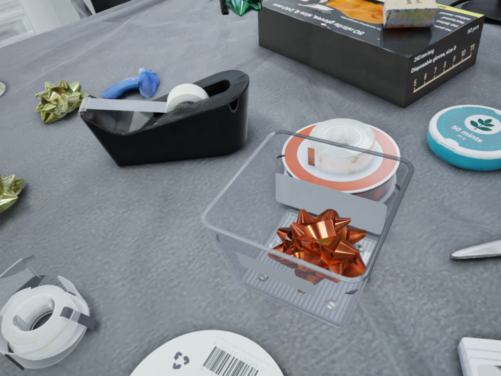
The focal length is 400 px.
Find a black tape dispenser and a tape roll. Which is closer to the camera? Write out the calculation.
Black tape dispenser: at (176, 134), depth ≈ 37.7 cm
Tape roll: at (37, 303), depth ≈ 28.3 cm
Comparison: 28.3 < 37.7
Closer: tape roll
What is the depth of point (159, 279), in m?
0.30
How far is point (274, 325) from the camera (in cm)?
26.4
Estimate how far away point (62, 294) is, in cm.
27.7
